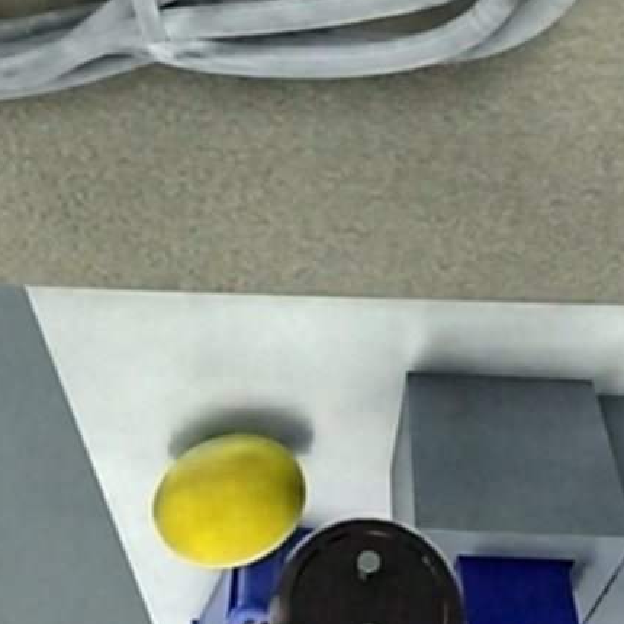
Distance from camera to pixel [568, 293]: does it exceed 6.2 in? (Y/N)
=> Y.
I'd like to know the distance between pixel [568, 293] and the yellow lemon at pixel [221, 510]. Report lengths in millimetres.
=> 195 mm.
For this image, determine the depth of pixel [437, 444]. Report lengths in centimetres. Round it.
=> 35 cm.
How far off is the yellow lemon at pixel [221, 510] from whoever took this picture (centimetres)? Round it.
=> 38 cm.
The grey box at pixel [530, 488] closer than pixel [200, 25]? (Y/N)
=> N.
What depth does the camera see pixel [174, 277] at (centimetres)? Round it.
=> 28 cm.
